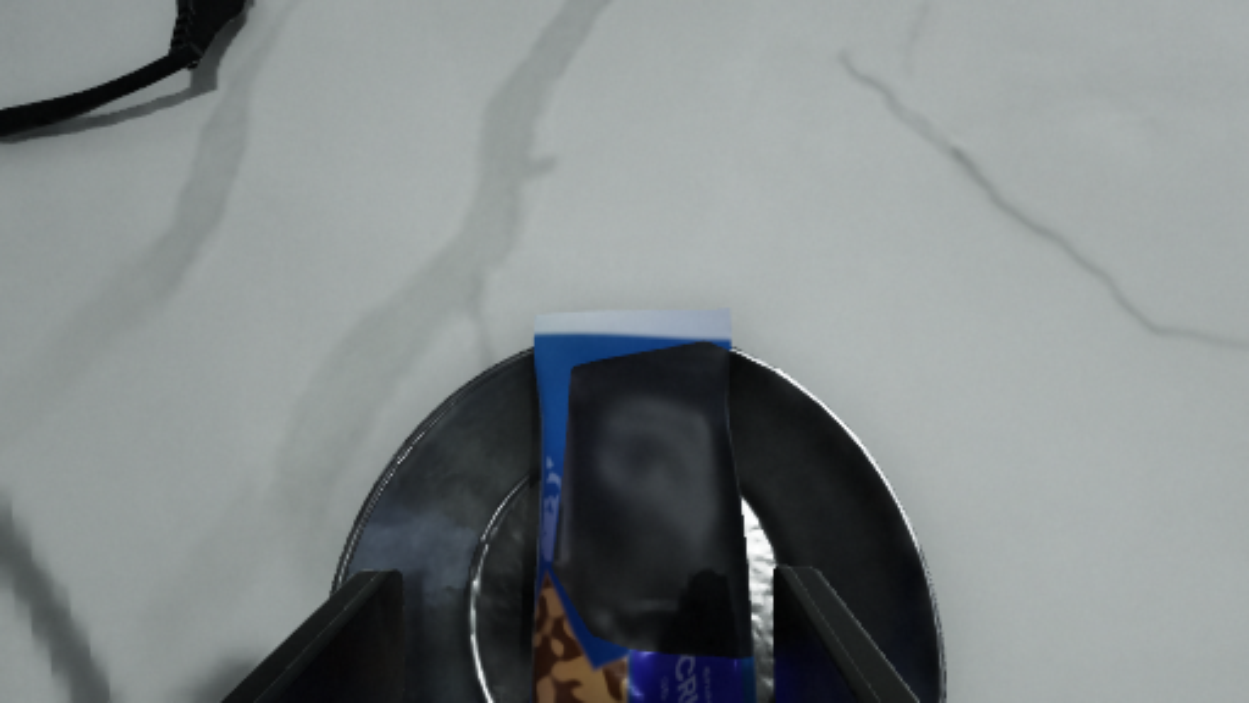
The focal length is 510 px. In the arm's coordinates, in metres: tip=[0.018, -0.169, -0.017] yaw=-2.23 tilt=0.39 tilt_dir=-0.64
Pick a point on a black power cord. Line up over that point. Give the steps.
Black power cord: pixel (189, 37)
Where the gripper would land: (599, 596)
Gap right in the image ≈ -0.148 m
Gap up in the image ≈ 0.175 m
Image right, in the arm's axes = (cos(yaw), sin(yaw)) = (cos(-2.23), sin(-2.23)) = (-0.612, -0.790)
Image up, in the arm's axes = (-sin(yaw), cos(yaw)) = (0.790, -0.612)
Move = gap right × image right + gap up × image up = -0.148 × (-0.612, -0.790) + 0.175 × (0.790, -0.612) = (0.229, 0.010) m
Target = tip + move = (0.018, -0.169) + (0.229, 0.010) = (0.247, -0.159) m
Distance to move = √(0.229² + 0.010²) = 0.229 m
Lined up before moving (within 0.02 m)? 0.229 ≥ 0.02, so no
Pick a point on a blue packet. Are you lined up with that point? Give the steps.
Blue packet: pixel (659, 416)
Where the gripper would land: (599, 596)
Gap right in the image ≈ 0.012 m
Gap up in the image ≈ 0.036 m
Image right, in the arm's axes = (cos(yaw), sin(yaw)) = (cos(-2.23), sin(-2.23)) = (-0.612, -0.790)
Image up, in the arm's axes = (-sin(yaw), cos(yaw)) = (0.790, -0.612)
Move = gap right × image right + gap up × image up = 0.012 × (-0.612, -0.790) + 0.036 × (0.790, -0.612) = (0.021, -0.032) m
Target = tip + move = (0.018, -0.169) + (0.021, -0.032) = (0.039, -0.201) m
Distance to move = √(0.021² + (-0.032)²) = 0.038 m
Lined up (within 0.02 m)? 0.038 ≥ 0.02, so no
